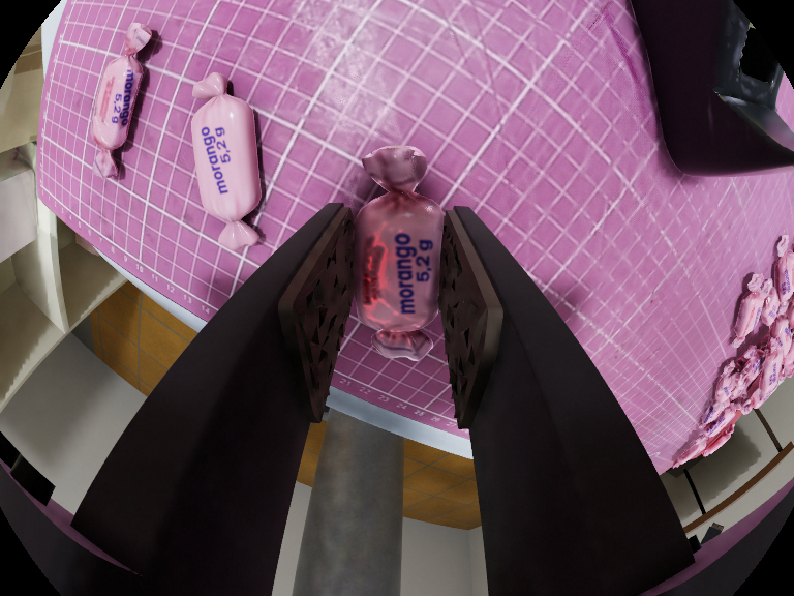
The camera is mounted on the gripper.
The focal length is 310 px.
depth to the pink wrapped candy at column 232, row 135	7.0 centimeters.
lateral correction for the pink wrapped candy at column 232, row 135	Left by 4.7 centimeters.
